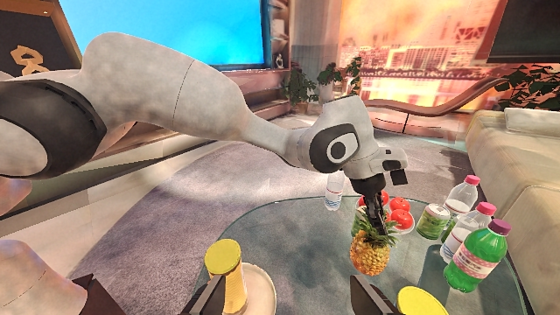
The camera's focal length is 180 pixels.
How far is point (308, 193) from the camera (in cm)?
145.3
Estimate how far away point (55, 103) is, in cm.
18.0
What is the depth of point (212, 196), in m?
1.444
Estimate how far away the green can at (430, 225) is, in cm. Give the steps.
Actual span ≈ 12.3 cm
Edge pixels: (425, 237), (441, 205)
Span in the image = √((441 − 425)² + (237 − 205)²) = 36 px
Depth = focal length × actual span ÷ span in the image = 180 × 12.3 ÷ 36 = 61.5 cm
